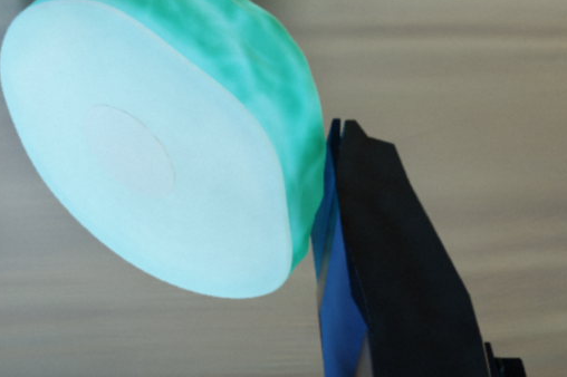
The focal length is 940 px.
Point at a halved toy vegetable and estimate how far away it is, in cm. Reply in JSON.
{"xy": [121, 134], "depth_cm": 14.2}
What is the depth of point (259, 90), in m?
0.125
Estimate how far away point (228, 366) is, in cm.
26.1
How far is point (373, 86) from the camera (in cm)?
18.5
